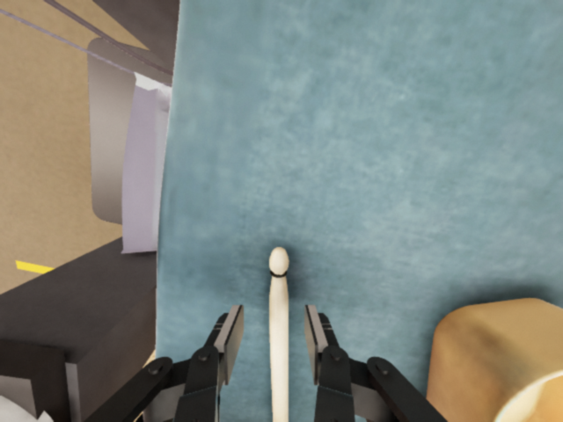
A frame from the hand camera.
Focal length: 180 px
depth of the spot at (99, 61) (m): 0.57
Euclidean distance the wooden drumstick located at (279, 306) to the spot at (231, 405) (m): 0.14
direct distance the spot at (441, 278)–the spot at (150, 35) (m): 0.49
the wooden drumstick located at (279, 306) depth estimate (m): 0.13
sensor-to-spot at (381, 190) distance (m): 0.13
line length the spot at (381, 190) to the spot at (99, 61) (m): 0.90
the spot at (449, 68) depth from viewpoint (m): 0.11
